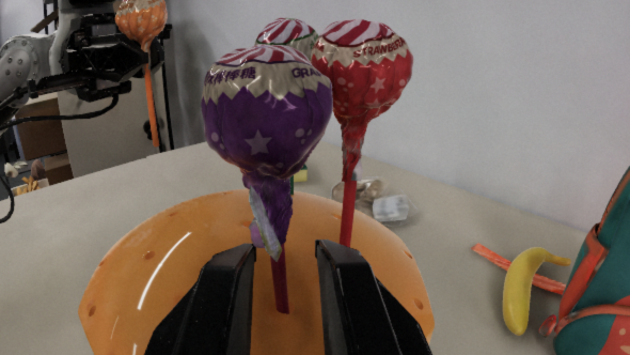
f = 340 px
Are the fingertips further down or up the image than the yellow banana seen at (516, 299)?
up
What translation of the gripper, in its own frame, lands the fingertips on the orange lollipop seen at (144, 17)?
left: 0.073m / up: 0.074m / forward: 0.084m
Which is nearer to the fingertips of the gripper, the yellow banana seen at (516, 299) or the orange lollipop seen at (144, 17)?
the orange lollipop
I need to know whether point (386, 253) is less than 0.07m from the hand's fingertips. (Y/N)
Y
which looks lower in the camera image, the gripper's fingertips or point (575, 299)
point (575, 299)
